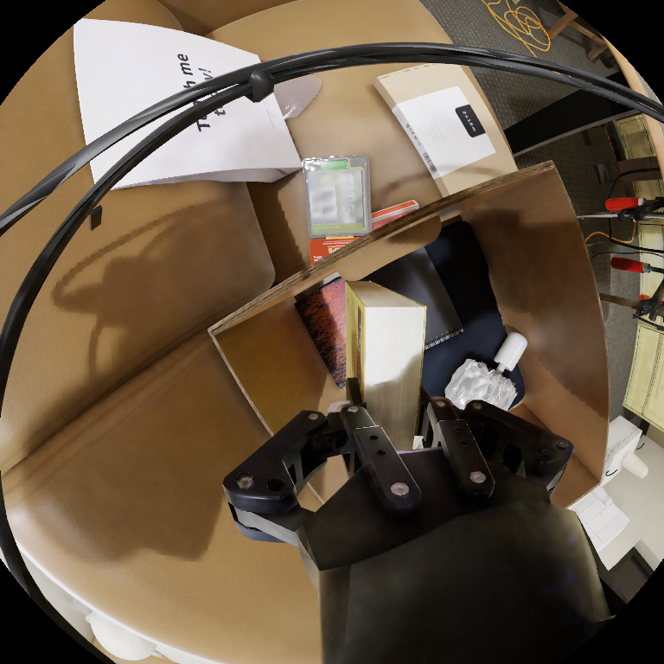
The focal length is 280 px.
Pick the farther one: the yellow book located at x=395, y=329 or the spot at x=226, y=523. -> The spot at x=226, y=523.
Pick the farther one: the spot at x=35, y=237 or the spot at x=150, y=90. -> The spot at x=150, y=90.
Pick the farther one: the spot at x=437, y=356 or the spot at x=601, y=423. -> The spot at x=437, y=356.
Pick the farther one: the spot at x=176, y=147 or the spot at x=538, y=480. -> The spot at x=176, y=147.
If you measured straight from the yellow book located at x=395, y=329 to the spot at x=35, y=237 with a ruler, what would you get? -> About 213 mm.
